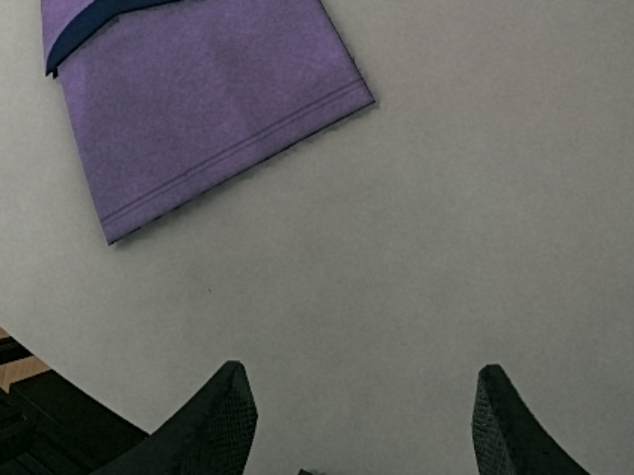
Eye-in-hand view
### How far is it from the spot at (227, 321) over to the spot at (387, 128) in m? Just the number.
0.172

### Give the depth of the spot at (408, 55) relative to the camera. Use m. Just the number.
0.304

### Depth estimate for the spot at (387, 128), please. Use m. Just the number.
0.307

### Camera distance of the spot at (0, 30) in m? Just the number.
0.367

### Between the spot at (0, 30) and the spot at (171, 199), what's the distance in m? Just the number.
0.276

